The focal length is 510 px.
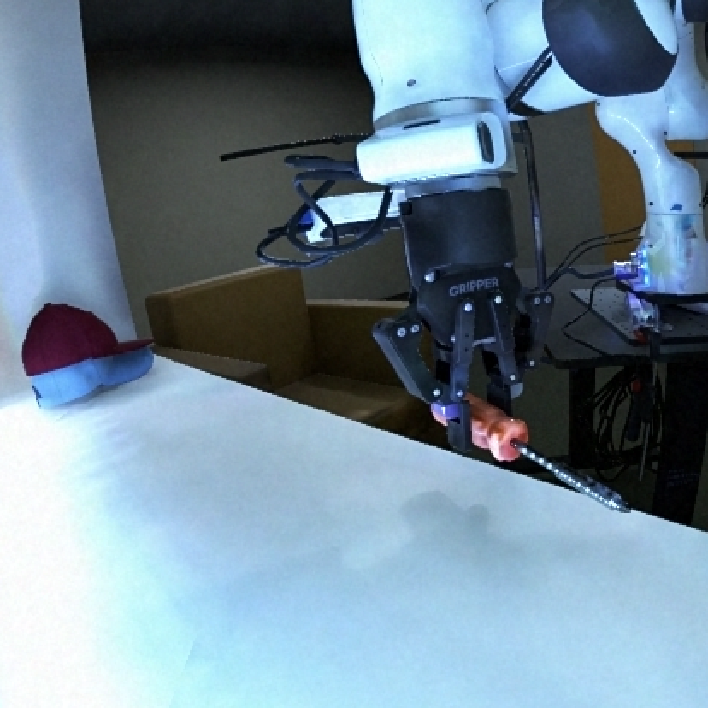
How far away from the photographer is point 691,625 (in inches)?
7.72

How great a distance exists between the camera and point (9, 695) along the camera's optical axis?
0.500 ft

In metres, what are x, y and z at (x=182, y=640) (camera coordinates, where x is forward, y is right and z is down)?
(0.255, -0.103, 0.168)

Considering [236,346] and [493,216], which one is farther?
[236,346]

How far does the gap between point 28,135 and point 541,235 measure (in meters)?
1.116

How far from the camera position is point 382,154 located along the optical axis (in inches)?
9.60

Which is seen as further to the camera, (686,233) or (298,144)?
(298,144)

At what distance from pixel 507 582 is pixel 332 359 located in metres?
1.610

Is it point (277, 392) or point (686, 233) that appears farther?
point (277, 392)

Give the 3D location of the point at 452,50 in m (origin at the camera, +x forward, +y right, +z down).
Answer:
(0.260, 0.057, -0.180)

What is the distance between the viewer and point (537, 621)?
231 mm

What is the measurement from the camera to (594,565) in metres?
0.262

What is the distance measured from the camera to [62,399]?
2.648 feet

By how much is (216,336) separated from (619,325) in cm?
121.1

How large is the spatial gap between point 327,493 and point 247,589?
0.121 metres

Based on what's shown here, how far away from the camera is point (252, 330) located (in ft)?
5.582

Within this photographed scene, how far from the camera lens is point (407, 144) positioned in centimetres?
23.7
